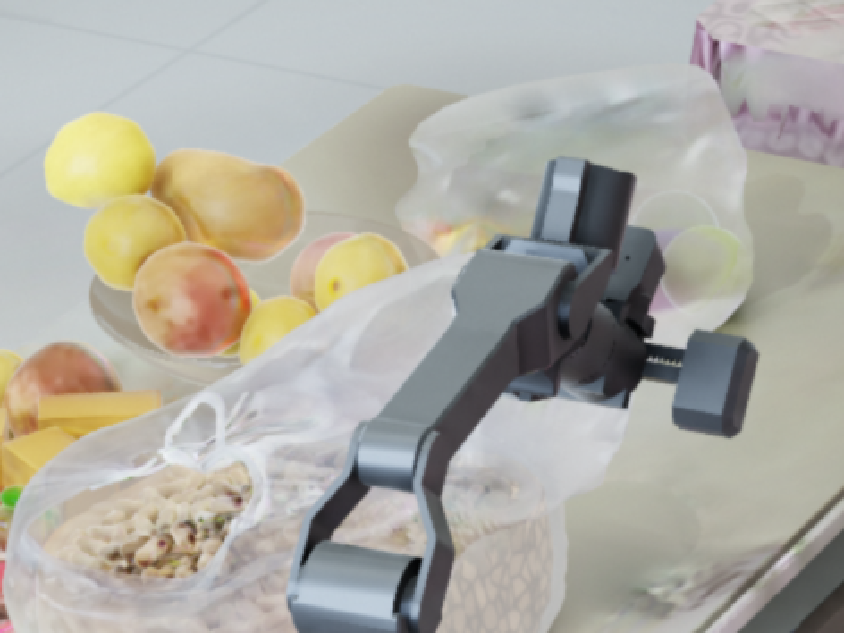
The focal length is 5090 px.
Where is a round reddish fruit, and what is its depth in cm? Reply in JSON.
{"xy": [183, 278], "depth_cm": 382.2}
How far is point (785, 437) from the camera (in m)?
3.858
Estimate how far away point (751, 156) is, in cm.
431.8
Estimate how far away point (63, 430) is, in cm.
374.6
